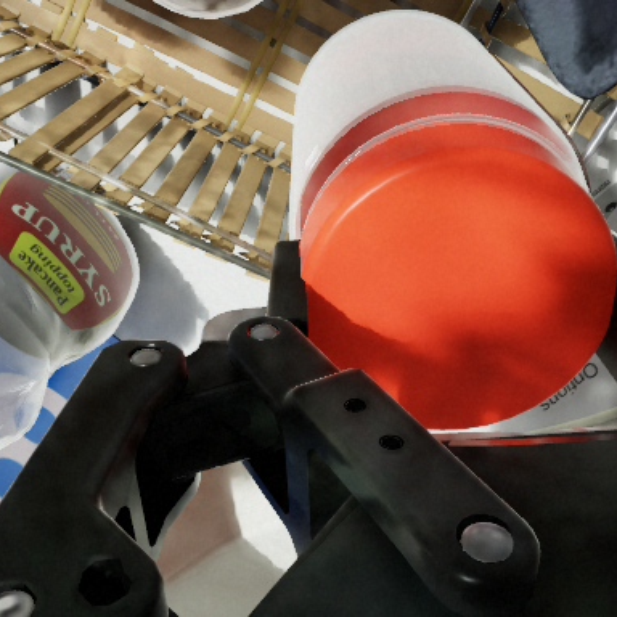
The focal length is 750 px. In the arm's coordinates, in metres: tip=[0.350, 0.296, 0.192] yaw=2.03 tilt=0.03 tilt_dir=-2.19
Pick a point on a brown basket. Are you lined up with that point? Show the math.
Brown basket: pixel (124, 84)
Where the gripper would land: (397, 151)
Gap right in the picture ≈ -0.115 m
Gap up in the picture ≈ 0.004 m
Picture right, in the arm's axes = (cos(yaw), sin(yaw)) = (cos(2.03), sin(2.03)) = (-0.443, 0.896)
Picture up, in the arm's axes = (-sin(yaw), cos(yaw)) = (-0.896, -0.443)
Move = gap right × picture right + gap up × picture up = -0.115 × (-0.443, 0.896) + 0.004 × (-0.896, -0.443) = (0.047, -0.105) m
Target = tip + move = (0.350, 0.296) + (0.047, -0.105) = (0.397, 0.191) m
Length of the move = √(0.047² + (-0.105)²) = 0.115 m
Lined up (within 0.02 m)? 0.115 ≥ 0.02, so no
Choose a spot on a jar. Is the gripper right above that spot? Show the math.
Jar: pixel (370, 74)
Where the gripper would land: (397, 151)
Gap right in the picture ≈ -0.014 m
Gap up in the picture ≈ 0.038 m
Picture right, in the arm's axes = (cos(yaw), sin(yaw)) = (cos(2.03), sin(2.03)) = (-0.443, 0.896)
Picture up, in the arm's axes = (-sin(yaw), cos(yaw)) = (-0.896, -0.443)
Move = gap right × picture right + gap up × picture up = -0.014 × (-0.443, 0.896) + 0.038 × (-0.896, -0.443) = (-0.028, -0.029) m
Target = tip + move = (0.350, 0.296) + (-0.028, -0.029) = (0.322, 0.267) m
Length of the move = √((-0.028)² + (-0.029)²) = 0.040 m
Lined up (within 0.02 m)? 0.040 ≥ 0.02, so no
